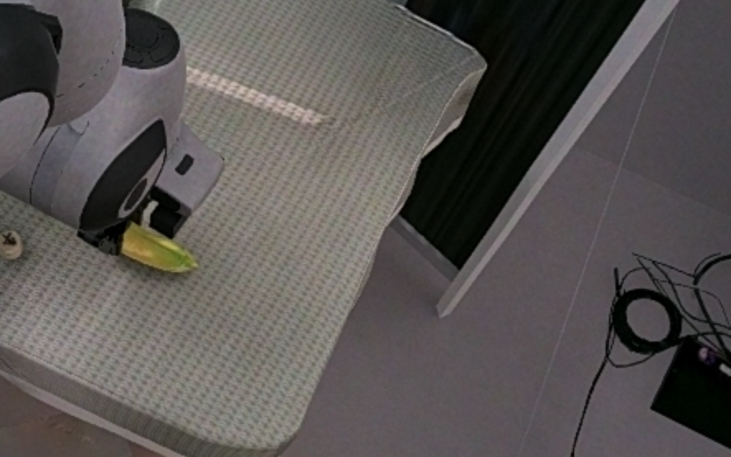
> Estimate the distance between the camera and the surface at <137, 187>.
About 0.89 m.
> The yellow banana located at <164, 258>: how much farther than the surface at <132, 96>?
About 0.29 m.
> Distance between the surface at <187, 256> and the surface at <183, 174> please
About 0.19 m.
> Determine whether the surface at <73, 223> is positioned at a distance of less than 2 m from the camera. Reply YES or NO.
YES.
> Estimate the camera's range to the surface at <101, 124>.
About 0.86 m.
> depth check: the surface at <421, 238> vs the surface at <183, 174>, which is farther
The surface at <421, 238>.
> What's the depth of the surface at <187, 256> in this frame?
About 1.17 m.
